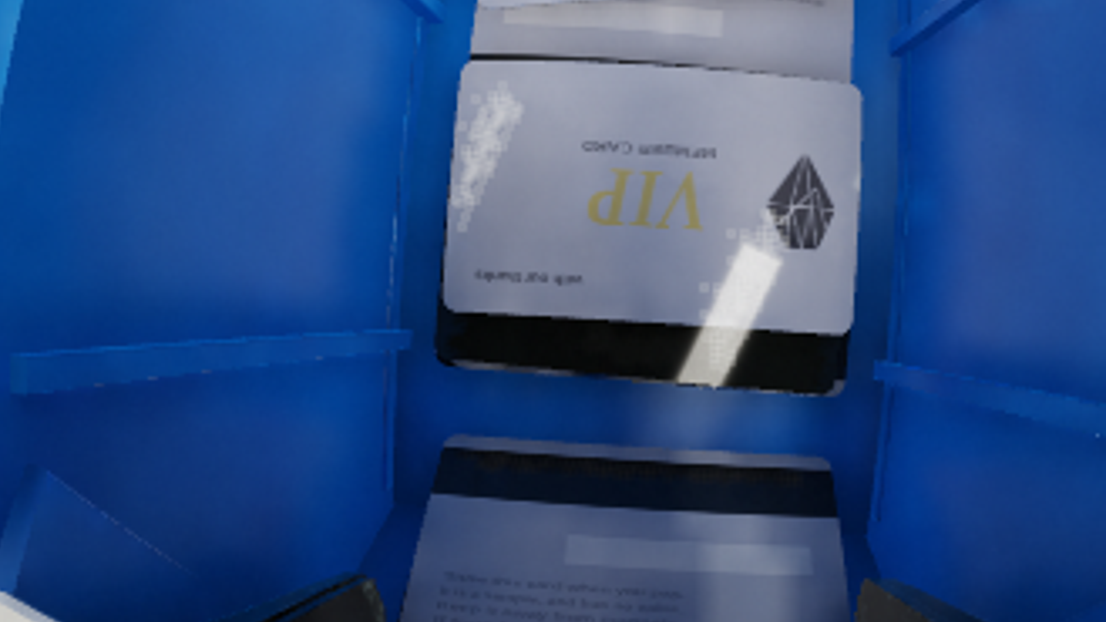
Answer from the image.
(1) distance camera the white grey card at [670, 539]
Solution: 14.8 centimeters
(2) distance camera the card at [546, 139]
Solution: 15.0 centimeters
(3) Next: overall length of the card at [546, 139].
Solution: 8.5 centimeters
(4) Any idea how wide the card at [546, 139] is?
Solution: 5.4 centimeters
